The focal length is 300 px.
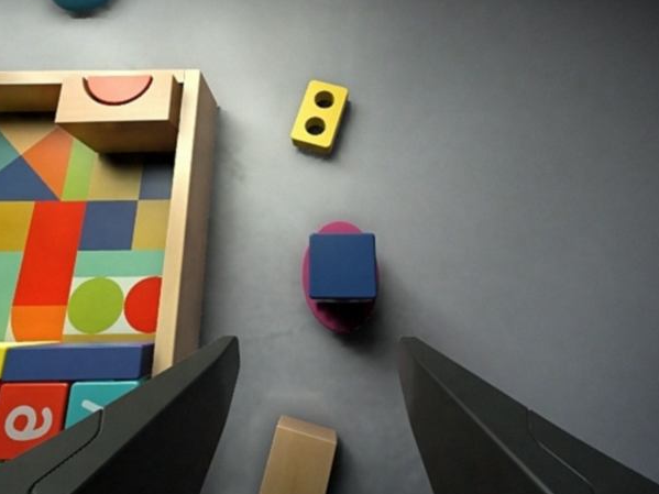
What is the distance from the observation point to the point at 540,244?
0.18 m

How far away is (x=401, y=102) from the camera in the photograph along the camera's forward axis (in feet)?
0.66

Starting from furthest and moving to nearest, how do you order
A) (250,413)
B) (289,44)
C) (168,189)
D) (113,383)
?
(289,44) > (168,189) > (250,413) > (113,383)

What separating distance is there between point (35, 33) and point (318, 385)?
307 mm

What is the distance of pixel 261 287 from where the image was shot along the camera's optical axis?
171mm

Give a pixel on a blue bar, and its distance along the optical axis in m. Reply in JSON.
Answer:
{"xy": [122, 352], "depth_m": 0.128}

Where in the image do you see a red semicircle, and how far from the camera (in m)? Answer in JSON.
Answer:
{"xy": [123, 88], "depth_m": 0.158}

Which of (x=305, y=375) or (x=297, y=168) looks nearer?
(x=305, y=375)

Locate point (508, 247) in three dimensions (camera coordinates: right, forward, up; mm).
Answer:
(105, 179, 0)

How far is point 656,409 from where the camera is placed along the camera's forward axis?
0.16 metres

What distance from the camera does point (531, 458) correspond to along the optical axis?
0.04 meters

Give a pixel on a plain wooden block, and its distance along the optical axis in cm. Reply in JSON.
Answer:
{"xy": [307, 448], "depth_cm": 14.0}

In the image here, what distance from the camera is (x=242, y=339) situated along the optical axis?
164 millimetres

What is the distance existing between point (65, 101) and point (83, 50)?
0.281 feet

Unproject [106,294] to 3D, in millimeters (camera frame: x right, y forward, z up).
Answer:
(-123, 162, -26)

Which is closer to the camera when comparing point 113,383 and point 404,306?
point 113,383

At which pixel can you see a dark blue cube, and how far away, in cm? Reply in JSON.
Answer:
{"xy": [351, 277], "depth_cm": 12.8}

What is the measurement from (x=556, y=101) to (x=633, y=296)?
0.13m

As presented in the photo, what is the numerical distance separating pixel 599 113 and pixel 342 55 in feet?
0.57

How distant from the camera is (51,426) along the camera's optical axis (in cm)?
12.1

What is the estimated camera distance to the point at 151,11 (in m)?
0.21

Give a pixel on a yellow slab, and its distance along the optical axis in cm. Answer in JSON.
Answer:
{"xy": [329, 94], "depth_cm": 19.3}
